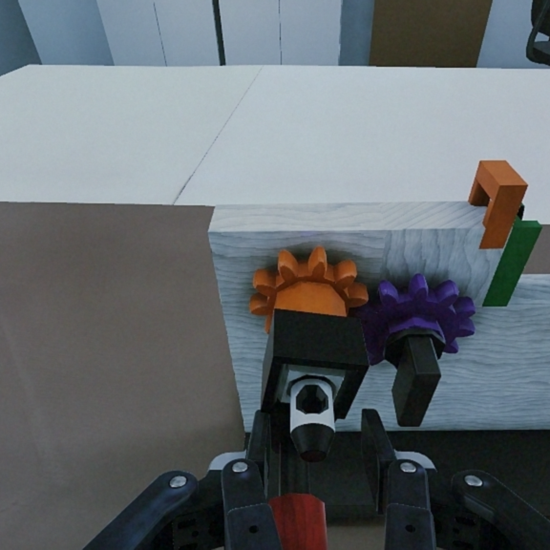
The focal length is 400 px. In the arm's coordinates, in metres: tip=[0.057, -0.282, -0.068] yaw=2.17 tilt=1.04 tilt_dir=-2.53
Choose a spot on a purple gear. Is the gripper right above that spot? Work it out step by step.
Purple gear: at (409, 312)
Spot straight below the gripper: (315, 447)
Error right in the image ~ 0.046 m
Error up in the image ~ 0.046 m
Image right, in the arm's axes = (cos(yaw), sin(yaw)) = (cos(2.17), sin(2.17)) = (-0.564, 0.826)
Image up, in the arm's axes = (-sin(yaw), cos(yaw)) = (-0.826, -0.564)
Move = error right * image right + error up * image up = 0.046 * (-0.564, 0.826) + 0.046 * (-0.826, -0.564) = (-0.064, 0.012) m
Target = tip + move = (0.057, -0.282) + (-0.064, 0.012) = (-0.007, -0.270) m
Distance to move = sqrt((-0.064)**2 + 0.012**2) = 0.065 m
Lined up (within 0.02 m)? 0.065 >= 0.02, so no
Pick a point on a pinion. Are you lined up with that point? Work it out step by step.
Pinion: at (296, 285)
Spot straight below the gripper: (315, 447)
Error right in the image ~ -0.008 m
Error up in the image ~ 0.044 m
Image right, in the arm's axes = (cos(yaw), sin(yaw)) = (cos(2.17), sin(2.17)) = (-0.564, 0.826)
Image up, in the arm's axes = (-sin(yaw), cos(yaw)) = (-0.826, -0.564)
Move = error right * image right + error up * image up = -0.008 * (-0.564, 0.826) + 0.044 * (-0.826, -0.564) = (-0.032, -0.031) m
Target = tip + move = (0.057, -0.282) + (-0.032, -0.031) = (0.025, -0.313) m
Distance to move = sqrt((-0.032)**2 + (-0.031)**2) = 0.045 m
Lined up (within 0.02 m)? 0.045 >= 0.02, so no
